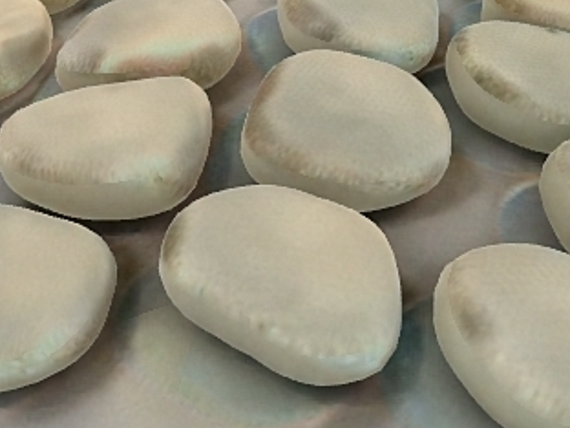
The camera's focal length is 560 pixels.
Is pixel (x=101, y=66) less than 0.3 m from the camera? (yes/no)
yes
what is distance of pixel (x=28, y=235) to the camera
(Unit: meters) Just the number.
0.120
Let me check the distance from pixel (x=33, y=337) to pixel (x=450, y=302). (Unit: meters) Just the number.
0.085
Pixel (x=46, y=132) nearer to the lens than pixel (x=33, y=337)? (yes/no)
no
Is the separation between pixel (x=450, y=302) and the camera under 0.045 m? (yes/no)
no
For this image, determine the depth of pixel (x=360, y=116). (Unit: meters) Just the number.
0.138
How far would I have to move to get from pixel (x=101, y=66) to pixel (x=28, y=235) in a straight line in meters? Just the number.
0.063
